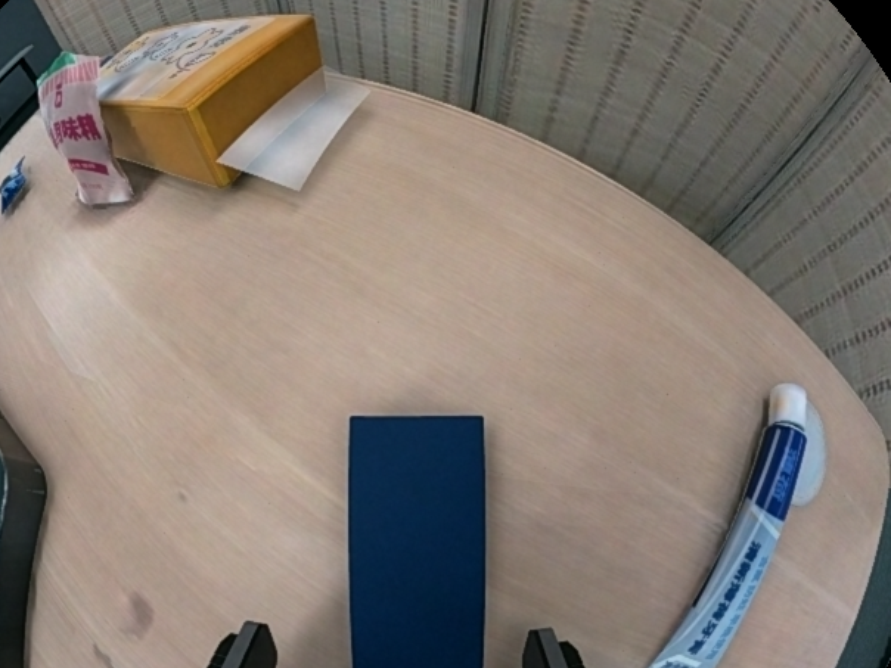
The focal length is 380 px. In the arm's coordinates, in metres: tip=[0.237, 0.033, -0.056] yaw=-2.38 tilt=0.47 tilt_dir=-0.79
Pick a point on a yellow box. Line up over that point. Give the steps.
Yellow box: at (179, 86)
Going straight down, the gripper lands at: (400, 624)
Gap right in the image ~ -0.144 m
Gap up in the image ~ 0.272 m
Image right, in the arm's axes = (cos(yaw), sin(yaw)) = (cos(-2.38), sin(-2.38)) = (-0.724, -0.690)
Image up, in the arm's axes = (-sin(yaw), cos(yaw)) = (0.690, -0.724)
Move = gap right * image right + gap up * image up = -0.144 * (-0.724, -0.690) + 0.272 * (0.690, -0.724) = (0.292, -0.098) m
Target = tip + move = (0.237, 0.033) + (0.292, -0.098) = (0.529, -0.065) m
Distance to move = sqrt(0.292**2 + (-0.098)**2) = 0.308 m
Lined up before moving (within 0.02 m)? 0.308 >= 0.02, so no
